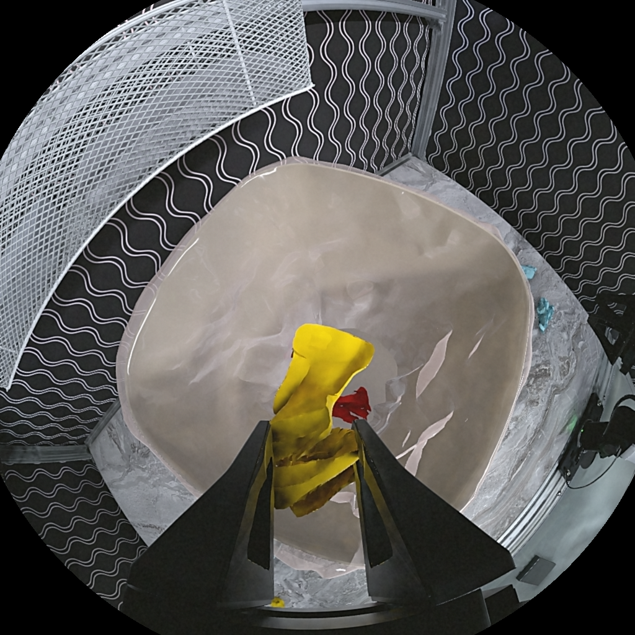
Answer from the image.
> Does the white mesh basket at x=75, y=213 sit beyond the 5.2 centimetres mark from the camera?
yes
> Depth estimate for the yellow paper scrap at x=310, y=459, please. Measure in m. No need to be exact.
0.09 metres
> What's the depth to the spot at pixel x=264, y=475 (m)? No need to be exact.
0.07 metres
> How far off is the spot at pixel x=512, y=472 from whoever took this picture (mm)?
270 millimetres
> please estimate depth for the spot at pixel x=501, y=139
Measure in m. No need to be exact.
0.32 metres
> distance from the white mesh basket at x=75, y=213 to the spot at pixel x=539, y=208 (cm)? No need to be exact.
76 centimetres
